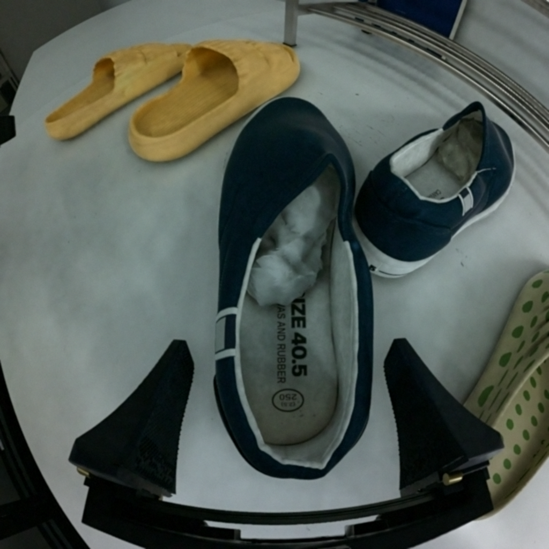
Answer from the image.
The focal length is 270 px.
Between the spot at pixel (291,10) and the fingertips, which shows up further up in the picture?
The spot at pixel (291,10) is further up in the picture.
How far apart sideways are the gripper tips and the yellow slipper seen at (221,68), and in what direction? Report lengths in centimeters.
Just about 7.3 centimetres to the left.
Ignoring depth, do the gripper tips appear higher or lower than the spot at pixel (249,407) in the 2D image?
The gripper tips are higher in the 2D image.
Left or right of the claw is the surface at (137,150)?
Going by the photo, left.
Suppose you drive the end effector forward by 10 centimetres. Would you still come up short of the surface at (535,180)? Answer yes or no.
yes
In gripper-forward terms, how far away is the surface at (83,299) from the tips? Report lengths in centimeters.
Something like 5.0 centimetres.
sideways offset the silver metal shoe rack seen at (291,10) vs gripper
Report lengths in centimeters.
Close to 1.9 centimetres to the right.
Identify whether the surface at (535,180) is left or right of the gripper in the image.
Right!
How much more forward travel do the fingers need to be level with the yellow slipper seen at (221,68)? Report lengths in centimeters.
It's 28.5 centimetres.
